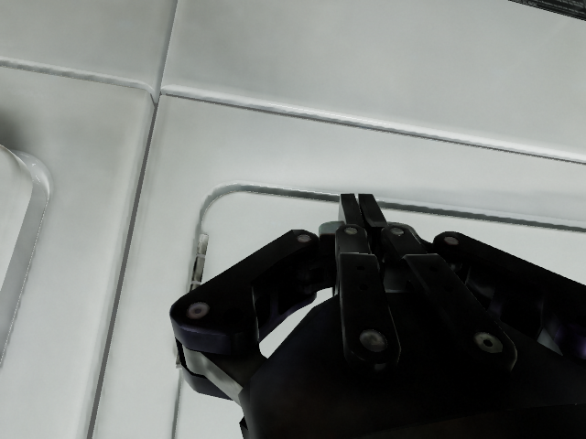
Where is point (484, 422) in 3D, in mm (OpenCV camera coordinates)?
(23, 24, 40)

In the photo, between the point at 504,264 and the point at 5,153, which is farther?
the point at 5,153

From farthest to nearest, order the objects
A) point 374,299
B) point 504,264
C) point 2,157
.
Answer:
1. point 2,157
2. point 504,264
3. point 374,299

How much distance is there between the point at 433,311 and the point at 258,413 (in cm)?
5.0

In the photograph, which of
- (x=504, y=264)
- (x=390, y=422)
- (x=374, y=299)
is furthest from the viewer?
(x=504, y=264)

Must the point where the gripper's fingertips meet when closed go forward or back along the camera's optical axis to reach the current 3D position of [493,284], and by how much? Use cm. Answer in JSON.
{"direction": "back", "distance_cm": 5.6}

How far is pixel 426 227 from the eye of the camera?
0.248 m

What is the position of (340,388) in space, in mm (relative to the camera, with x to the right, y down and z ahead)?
(10, 36, 71)

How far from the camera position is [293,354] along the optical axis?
0.079 metres

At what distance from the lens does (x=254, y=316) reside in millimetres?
86

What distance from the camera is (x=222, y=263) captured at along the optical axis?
20.6cm

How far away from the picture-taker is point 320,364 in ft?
0.251

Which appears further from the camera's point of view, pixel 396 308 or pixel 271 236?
pixel 271 236

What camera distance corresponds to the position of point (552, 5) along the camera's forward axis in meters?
0.381

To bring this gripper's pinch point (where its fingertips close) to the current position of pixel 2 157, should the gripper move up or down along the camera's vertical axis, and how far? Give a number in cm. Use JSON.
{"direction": "up", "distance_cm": 2.8}

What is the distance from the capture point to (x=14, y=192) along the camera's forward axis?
168mm

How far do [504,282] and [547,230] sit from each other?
21.8 centimetres

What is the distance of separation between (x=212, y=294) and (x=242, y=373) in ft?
0.074

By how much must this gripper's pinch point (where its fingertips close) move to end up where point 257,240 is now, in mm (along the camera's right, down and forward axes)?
(-53, 17, 44)

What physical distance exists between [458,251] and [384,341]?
0.192ft

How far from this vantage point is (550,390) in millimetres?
71

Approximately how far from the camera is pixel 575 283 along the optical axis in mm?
100

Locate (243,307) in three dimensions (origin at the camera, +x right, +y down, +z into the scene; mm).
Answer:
(-13, 23, 89)

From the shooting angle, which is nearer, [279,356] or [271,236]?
[279,356]

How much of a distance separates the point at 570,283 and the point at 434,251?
0.130 feet

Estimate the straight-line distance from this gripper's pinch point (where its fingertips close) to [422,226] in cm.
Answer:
9.9
